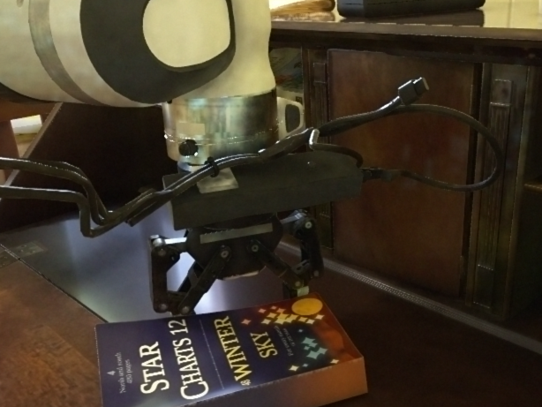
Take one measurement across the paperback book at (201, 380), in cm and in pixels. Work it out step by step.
Physical span ≈ 19.2 cm
Edges: (101, 395), (363, 357)
Span in pixels = √((363 - 101)² + (395 - 357)²) = 265 px
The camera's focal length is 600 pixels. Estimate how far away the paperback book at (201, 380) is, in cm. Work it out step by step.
Distance from the camera = focal length · physical span / span in pixels = 600 · 19.2 / 265 = 43.5 cm
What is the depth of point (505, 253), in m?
0.525
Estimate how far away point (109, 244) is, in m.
0.752
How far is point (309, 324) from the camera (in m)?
0.502
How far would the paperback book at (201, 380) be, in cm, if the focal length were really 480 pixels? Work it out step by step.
Distance from the camera = focal length · physical span / span in pixels = 480 · 19.2 / 265 = 34.8 cm
